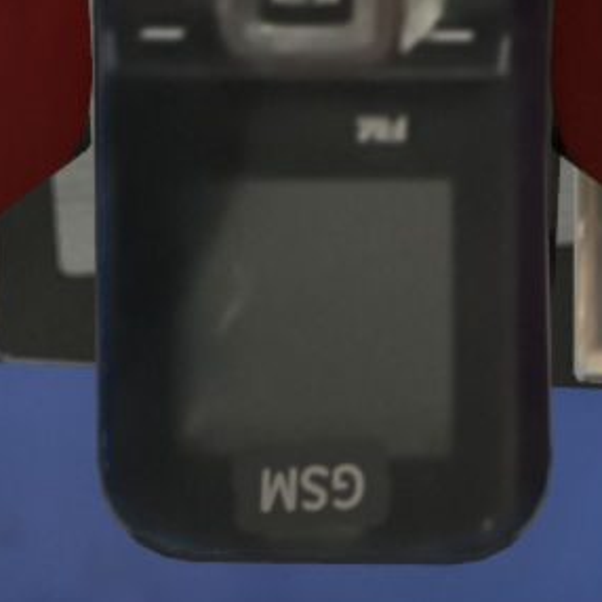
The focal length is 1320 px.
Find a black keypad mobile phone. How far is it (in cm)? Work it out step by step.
Location: (394, 245)
Opposite edges: (94, 94), (544, 91)
Apparent size = sqrt((544 - 94)^2 + (94 - 91)^2) = 450 px
Actual size: about 4.8 cm
Distance = focal length * actual size / apparent size = 1320 * 4.8 / 450 = 14.1 cm
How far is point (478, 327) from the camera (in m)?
0.143
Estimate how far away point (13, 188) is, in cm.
12.3
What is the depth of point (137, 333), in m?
0.142
